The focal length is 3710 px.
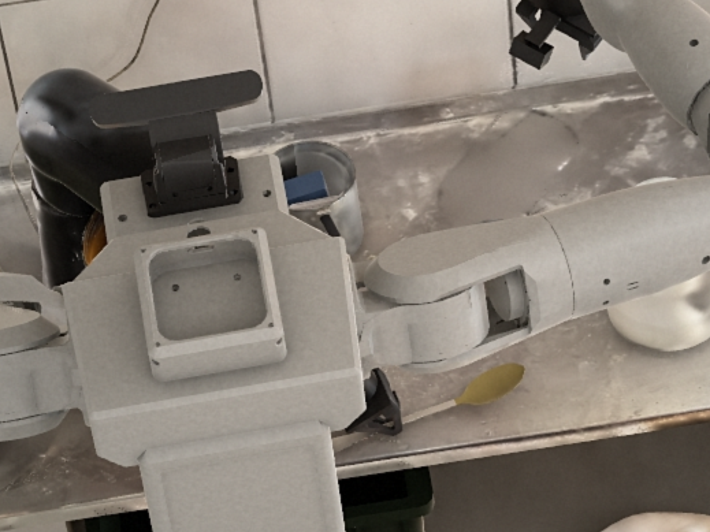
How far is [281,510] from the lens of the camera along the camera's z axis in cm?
360.6

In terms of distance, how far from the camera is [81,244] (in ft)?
15.048

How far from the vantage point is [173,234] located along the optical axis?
3611mm

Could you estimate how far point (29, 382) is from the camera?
146.37 inches

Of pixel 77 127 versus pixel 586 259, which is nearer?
pixel 586 259

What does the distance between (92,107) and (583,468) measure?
1.501m

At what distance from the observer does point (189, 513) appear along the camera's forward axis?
11.775 ft

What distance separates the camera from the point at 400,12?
4.757m

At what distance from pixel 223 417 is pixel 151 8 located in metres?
1.288

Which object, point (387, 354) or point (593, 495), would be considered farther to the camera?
point (593, 495)

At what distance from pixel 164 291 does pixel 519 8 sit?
0.925 meters

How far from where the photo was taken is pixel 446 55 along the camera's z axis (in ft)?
15.818

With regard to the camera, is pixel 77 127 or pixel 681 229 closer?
pixel 681 229

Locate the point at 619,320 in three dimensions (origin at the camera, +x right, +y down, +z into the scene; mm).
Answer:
(325, 67, 4566)

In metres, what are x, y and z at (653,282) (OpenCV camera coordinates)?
(0.306, 0.017, 3.806)

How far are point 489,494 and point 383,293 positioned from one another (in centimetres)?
131.2

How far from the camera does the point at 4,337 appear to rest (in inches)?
146.21

